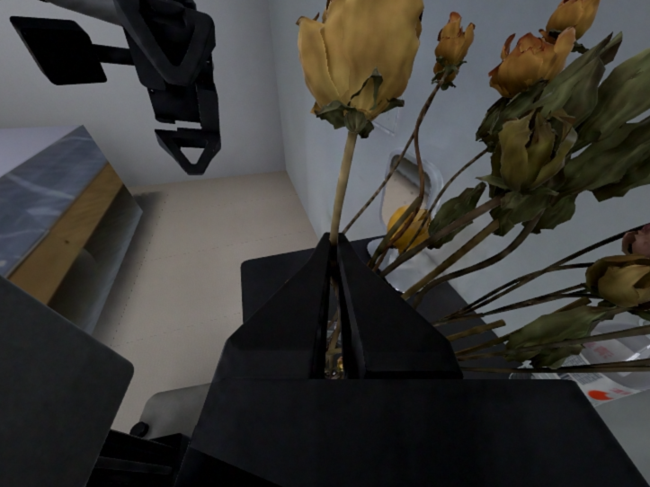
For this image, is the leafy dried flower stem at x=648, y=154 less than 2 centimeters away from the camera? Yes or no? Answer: no
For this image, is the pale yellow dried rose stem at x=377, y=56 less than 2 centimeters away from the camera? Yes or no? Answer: no
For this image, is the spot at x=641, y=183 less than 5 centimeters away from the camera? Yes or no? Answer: no
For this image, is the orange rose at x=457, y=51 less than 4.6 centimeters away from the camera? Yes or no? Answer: no
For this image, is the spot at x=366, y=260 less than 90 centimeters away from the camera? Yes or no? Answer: yes
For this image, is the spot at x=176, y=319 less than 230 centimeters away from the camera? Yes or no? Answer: yes
